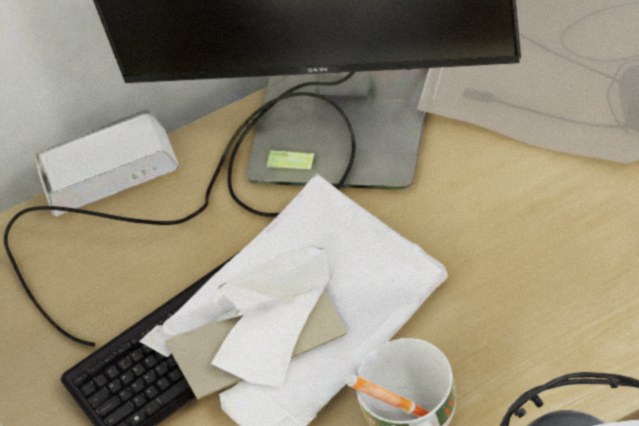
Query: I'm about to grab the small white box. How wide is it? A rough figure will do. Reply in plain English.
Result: Somewhere near 0.1m.
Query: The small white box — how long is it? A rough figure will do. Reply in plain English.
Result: I'd say 0.2m.
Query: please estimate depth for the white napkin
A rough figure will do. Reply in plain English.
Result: The depth is 2.0m.
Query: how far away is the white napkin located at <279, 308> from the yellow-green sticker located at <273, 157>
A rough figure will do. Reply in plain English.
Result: That's roughly 0.3m.
